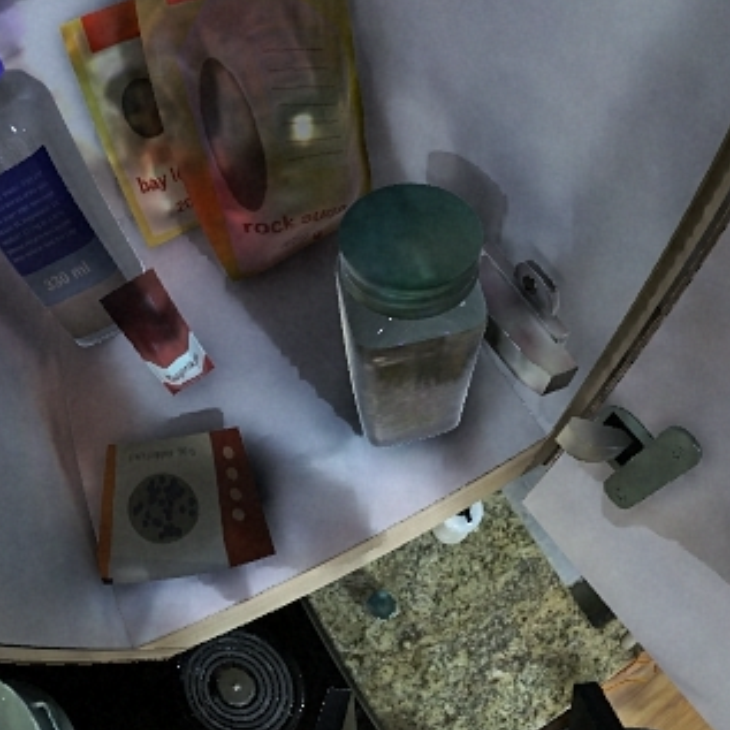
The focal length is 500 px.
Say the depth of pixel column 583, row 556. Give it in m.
~0.232 m
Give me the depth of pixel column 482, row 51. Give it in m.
~0.137 m
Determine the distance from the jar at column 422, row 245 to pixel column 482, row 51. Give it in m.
~0.072 m
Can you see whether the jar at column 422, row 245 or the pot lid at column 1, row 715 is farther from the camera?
the pot lid
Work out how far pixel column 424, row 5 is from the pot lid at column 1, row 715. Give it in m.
~1.030 m
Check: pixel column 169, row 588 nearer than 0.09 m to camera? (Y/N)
N
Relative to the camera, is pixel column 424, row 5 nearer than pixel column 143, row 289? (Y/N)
Y
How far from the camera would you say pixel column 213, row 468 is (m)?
~0.216 m
